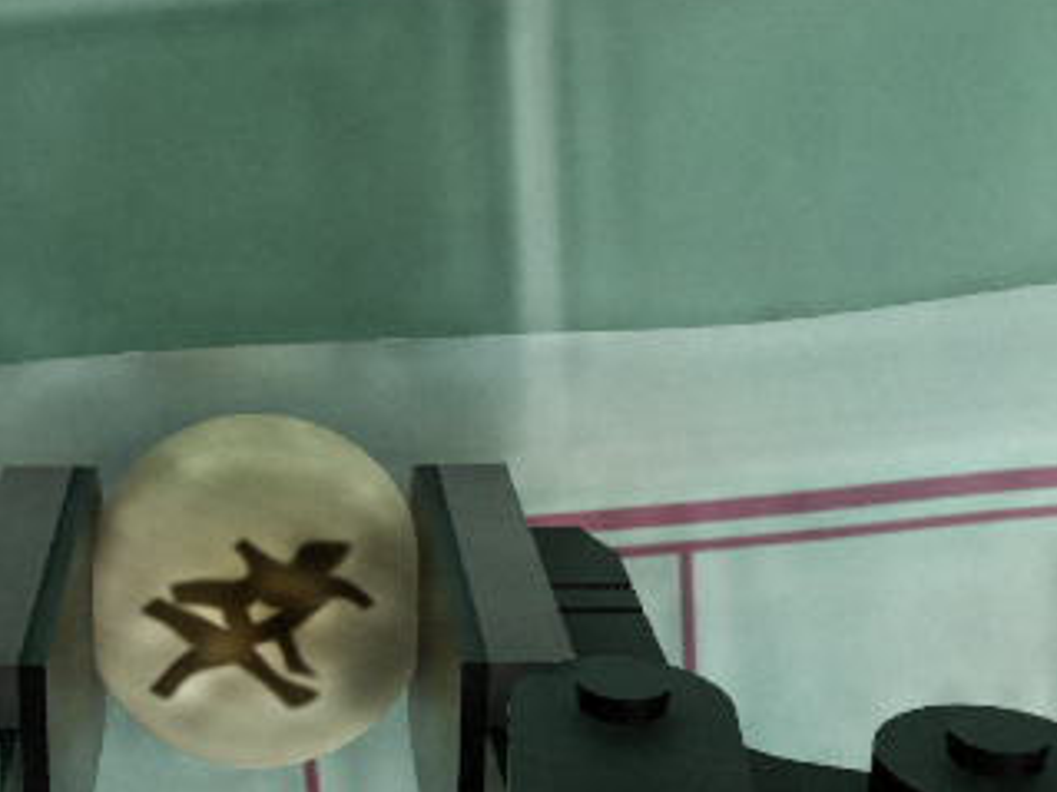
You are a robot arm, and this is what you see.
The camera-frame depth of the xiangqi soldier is 147 millimetres.
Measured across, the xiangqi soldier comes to 23 millimetres.
